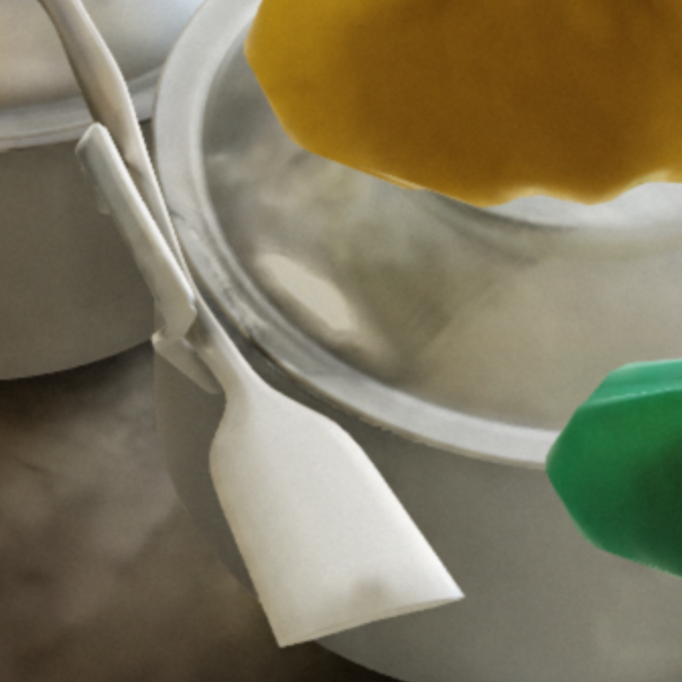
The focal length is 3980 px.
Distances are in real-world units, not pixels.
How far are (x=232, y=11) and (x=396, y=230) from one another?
13.0cm

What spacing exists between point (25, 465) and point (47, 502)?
0.064 feet

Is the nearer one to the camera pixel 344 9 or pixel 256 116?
pixel 344 9

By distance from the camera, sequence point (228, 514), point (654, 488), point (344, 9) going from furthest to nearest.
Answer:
point (228, 514), point (654, 488), point (344, 9)

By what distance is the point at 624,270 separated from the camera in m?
1.237

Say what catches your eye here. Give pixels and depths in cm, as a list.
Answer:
- steel spatula (275, 502): 118.8 cm

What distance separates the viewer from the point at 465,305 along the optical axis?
1.233 meters

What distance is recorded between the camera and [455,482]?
1.231 meters

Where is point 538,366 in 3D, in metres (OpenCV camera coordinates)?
(0.061, 0.008, 1.227)

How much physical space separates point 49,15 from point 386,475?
0.202 metres

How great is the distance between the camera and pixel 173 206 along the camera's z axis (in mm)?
1270

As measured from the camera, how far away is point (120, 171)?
1237 mm

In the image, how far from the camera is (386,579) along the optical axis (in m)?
1.171

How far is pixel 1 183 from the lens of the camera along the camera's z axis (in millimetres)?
1382

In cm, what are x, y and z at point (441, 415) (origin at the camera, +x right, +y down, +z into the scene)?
(3.1, 2.3, 122.2)

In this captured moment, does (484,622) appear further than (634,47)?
Yes

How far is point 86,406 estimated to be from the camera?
1475mm

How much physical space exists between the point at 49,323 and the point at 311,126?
1.782 feet
